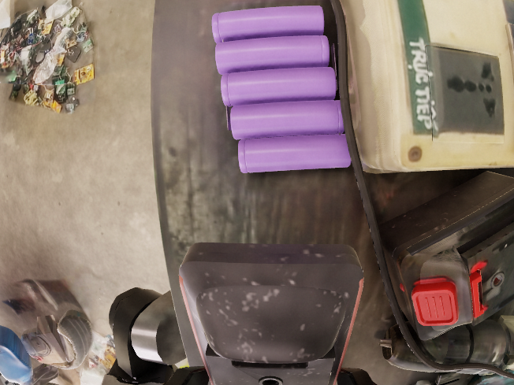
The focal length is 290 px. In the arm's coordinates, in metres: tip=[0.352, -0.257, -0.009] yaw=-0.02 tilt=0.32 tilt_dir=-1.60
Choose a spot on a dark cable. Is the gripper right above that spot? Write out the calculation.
Dark cable: at (376, 246)
Spot straight below the gripper: (275, 306)
Gap right in the image ≈ 0.059 m
Gap up in the image ≈ 0.059 m
Image right, in the arm's axes = (cos(yaw), sin(yaw)) = (cos(-0.02), sin(-0.02)) = (1.000, -0.020)
Image up, in the arm's axes = (-sin(yaw), cos(yaw)) = (0.020, 1.000)
Move = gap right × image right + gap up × image up = 0.059 × (1.000, -0.020) + 0.059 × (0.020, 1.000) = (0.060, 0.058) m
New position = tip + move = (0.352, -0.257) + (0.060, 0.058) = (0.412, -0.199) m
Distance to move = √(0.060² + 0.058²) = 0.083 m
Lined up (within 0.02 m)? 0.083 ≥ 0.02, so no
